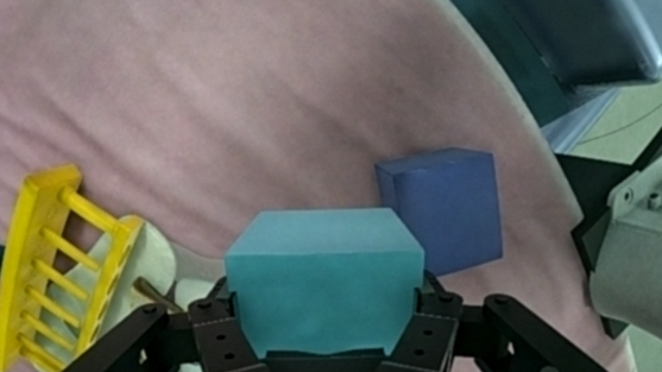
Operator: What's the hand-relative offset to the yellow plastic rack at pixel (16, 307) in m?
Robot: Left: 0.269 m, down: 0.067 m and forward: 0.047 m
